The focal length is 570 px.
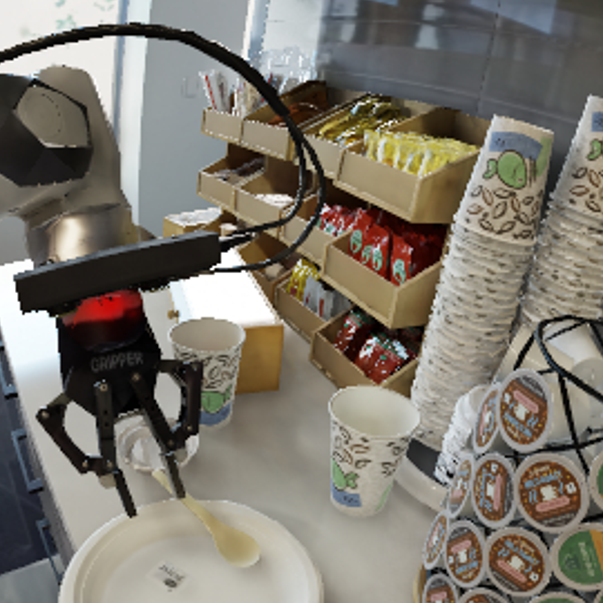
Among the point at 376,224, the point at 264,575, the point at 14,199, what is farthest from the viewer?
the point at 376,224

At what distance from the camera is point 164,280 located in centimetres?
36.7

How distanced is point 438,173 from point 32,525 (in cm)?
157.2

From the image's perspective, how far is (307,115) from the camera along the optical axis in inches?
39.52

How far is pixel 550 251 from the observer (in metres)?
0.528

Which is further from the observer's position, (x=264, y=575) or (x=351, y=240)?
(x=351, y=240)

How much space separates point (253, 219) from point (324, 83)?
30.3cm

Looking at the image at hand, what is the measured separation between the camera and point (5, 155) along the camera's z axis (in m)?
0.310

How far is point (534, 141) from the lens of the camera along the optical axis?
488mm

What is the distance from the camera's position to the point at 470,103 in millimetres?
778

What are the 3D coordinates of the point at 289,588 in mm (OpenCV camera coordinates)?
(-14, 245, 444)

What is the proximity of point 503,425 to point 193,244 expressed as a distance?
0.742ft

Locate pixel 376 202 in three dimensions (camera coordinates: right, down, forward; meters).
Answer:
(0.084, -0.117, 0.653)

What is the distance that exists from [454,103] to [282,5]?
558mm

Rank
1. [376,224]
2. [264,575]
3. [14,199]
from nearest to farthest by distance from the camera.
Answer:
1. [14,199]
2. [264,575]
3. [376,224]

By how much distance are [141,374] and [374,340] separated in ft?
1.313

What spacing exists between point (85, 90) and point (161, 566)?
40.7 cm

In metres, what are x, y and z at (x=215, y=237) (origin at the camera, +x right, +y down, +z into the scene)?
(-0.055, -0.042, 0.368)

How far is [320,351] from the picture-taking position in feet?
2.639

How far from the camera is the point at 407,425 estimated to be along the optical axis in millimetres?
545

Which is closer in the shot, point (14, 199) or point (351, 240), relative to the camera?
point (14, 199)

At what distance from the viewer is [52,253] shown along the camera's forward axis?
0.385 metres
